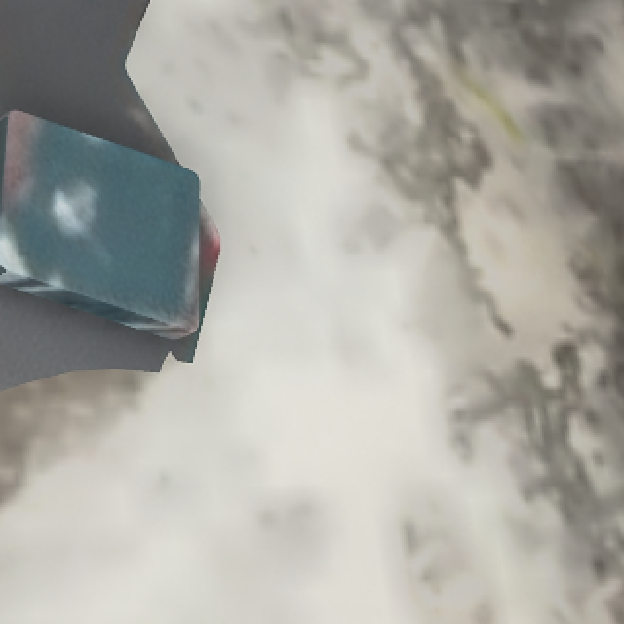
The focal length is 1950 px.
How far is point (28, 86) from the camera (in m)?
0.354
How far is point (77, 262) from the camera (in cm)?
34.1
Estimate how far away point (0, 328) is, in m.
0.339
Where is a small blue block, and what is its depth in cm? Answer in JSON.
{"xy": [135, 227], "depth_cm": 34.9}
